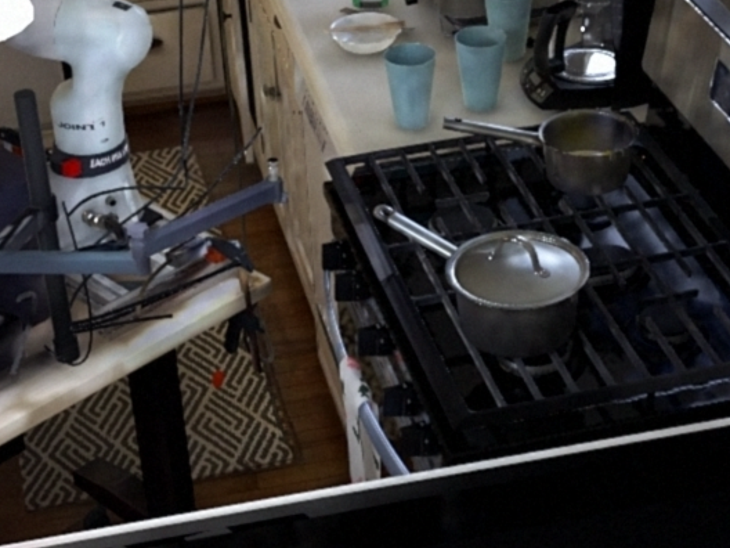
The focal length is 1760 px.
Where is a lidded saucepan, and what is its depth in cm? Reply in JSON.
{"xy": [521, 338], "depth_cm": 236.6}
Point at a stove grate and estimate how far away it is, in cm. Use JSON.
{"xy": [396, 294], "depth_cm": 254.5}
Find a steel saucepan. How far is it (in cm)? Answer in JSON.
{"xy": [568, 132], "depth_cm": 281.2}
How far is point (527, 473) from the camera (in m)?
2.236
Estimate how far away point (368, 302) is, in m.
2.726
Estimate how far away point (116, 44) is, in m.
2.631
